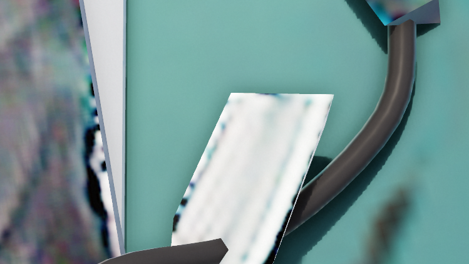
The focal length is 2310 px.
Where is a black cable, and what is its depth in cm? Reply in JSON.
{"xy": [258, 152], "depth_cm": 43.8}
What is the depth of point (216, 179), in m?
0.439
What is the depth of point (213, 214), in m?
0.438
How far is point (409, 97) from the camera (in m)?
0.452
